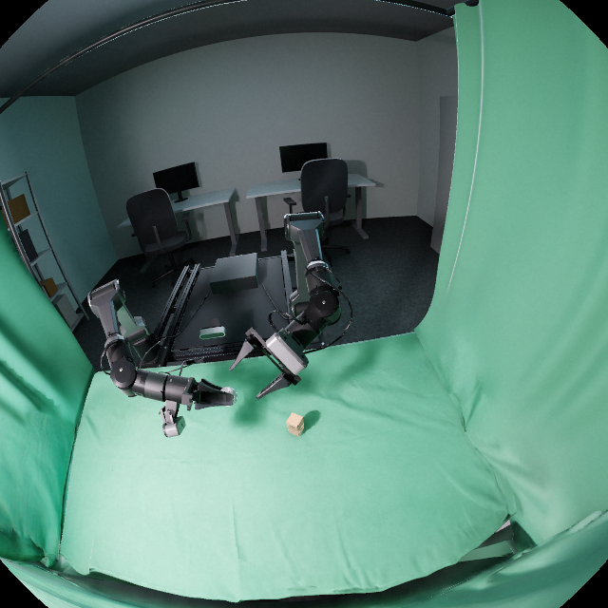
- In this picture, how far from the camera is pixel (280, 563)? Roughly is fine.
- roughly 37 cm
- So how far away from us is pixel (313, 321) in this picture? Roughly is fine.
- roughly 52 cm
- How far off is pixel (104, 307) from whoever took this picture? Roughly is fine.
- roughly 53 cm
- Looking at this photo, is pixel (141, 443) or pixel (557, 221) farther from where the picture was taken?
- pixel (141, 443)
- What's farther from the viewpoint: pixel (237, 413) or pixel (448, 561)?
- pixel (237, 413)
